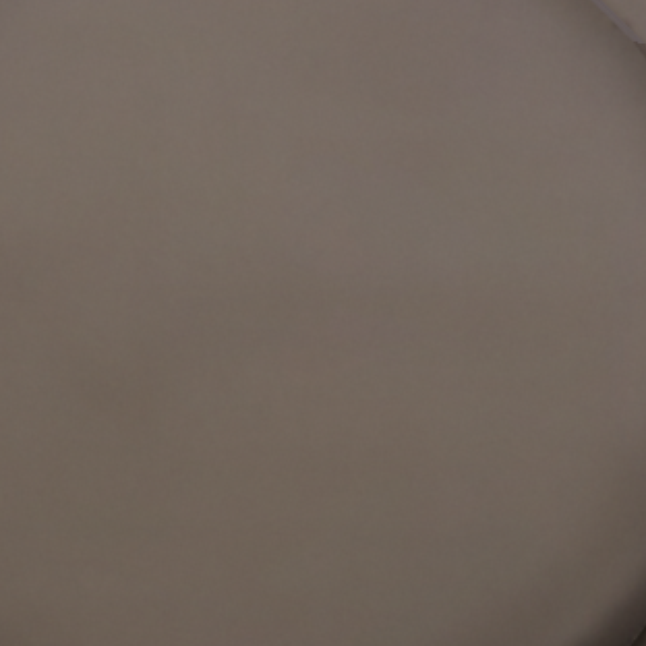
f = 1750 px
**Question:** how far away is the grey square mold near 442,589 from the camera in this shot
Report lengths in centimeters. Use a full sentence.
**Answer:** The picture puts the grey square mold near 442,589 at a depth of 11.8 cm.

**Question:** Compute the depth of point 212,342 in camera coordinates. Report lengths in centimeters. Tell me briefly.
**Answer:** The scene depth at point 212,342 is 11.4 cm.

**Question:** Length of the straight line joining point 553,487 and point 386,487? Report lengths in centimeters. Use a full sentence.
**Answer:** Measured point to point, point 553,487 and point 386,487 are 1.1 cm apart.

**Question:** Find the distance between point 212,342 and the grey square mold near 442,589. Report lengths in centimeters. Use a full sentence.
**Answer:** The segment joining point 212,342 and the grey square mold near 442,589 has a length of 2.3 cm.

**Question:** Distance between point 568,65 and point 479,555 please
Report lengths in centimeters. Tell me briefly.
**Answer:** The straight-line distance between point 568,65 and point 479,555 is 3.3 cm.

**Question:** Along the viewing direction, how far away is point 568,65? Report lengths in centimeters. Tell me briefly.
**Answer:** Point 568,65 is at a depth of 11.1 cm.

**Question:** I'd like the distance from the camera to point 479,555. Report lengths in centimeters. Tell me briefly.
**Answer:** The distance from the camera to point 479,555 is 11.8 cm.

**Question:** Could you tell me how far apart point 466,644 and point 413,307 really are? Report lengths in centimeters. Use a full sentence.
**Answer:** The segment joining point 466,644 and point 413,307 has a length of 2.4 cm.

